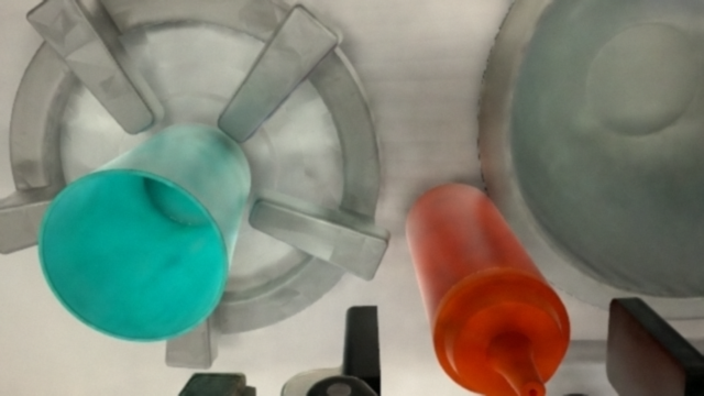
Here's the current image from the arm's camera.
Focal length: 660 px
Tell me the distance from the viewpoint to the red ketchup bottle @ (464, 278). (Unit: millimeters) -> Its depth is about 168 mm.
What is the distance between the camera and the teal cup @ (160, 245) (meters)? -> Roughly 0.218 m from the viewpoint.
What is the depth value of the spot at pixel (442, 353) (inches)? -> The depth is 6.6 in.
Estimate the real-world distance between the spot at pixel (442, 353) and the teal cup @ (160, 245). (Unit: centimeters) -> They're about 10.2 cm apart.
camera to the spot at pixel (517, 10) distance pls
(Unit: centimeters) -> Looks like 22.0 cm.
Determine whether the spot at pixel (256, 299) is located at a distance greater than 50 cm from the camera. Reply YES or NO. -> NO
